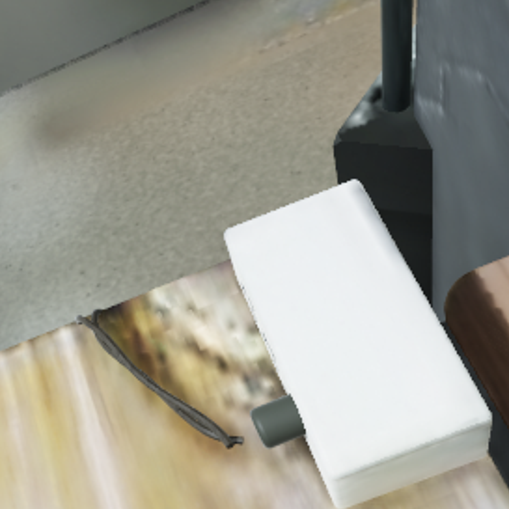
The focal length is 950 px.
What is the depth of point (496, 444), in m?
0.484
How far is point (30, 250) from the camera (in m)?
1.688
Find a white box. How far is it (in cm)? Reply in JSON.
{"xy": [304, 308], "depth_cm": 43.6}
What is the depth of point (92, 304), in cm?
159.3
